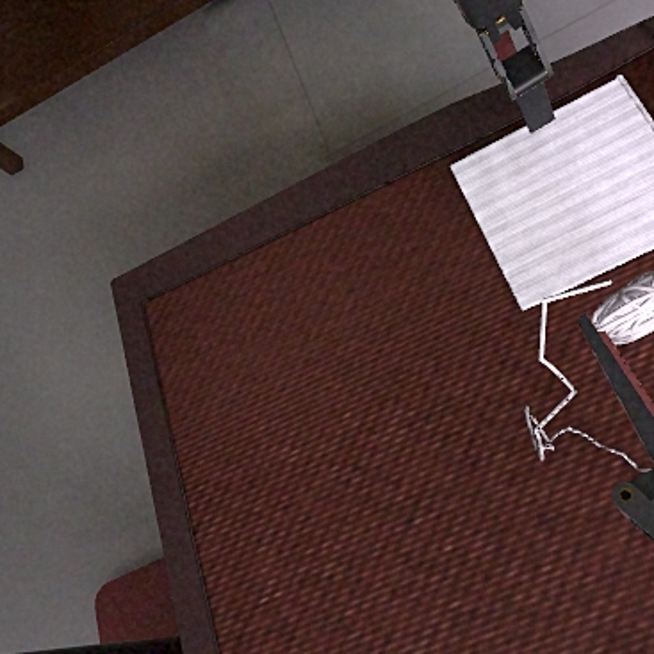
Between the surface at (571, 286) and the small white yarn ball seen at (645, 314), what's closest to the camera?
[A] the small white yarn ball seen at (645, 314)
[B] the surface at (571, 286)
-> A
Between the white knitted fabric seen at (601, 184) and the surface at (293, 196), what's closest to the camera?
[A] the white knitted fabric seen at (601, 184)
[B] the surface at (293, 196)
-> A
Between the surface at (565, 633) and the surface at (266, 621), what's closest to the camera?
[A] the surface at (266, 621)
[B] the surface at (565, 633)
-> B
Find the depth of the surface at (480, 458).
[A] 99.6 centimeters
[B] 54.0 centimeters
-> B
Depth estimate for the surface at (574, 480), please.
[A] 77.7 centimeters
[B] 32.8 centimeters
[C] 50.5 centimeters
-> C
What depth does the camera see the surface at (624, 539) at?
[A] 47.7 centimeters
[B] 5.5 centimeters
[C] 23.2 centimeters
[D] 11.3 centimeters
-> A
The white knitted fabric seen at (601, 184) to the surface at (293, 196), how far?
[A] 57.6 centimeters
[B] 30.0 centimeters
[C] 15.6 centimeters
[D] 8.2 centimeters
-> B
Measure how far the small white yarn ball seen at (645, 314) and the surface at (571, 286) are from each other.
[A] 27.1 centimeters
[B] 51.0 centimeters
-> A
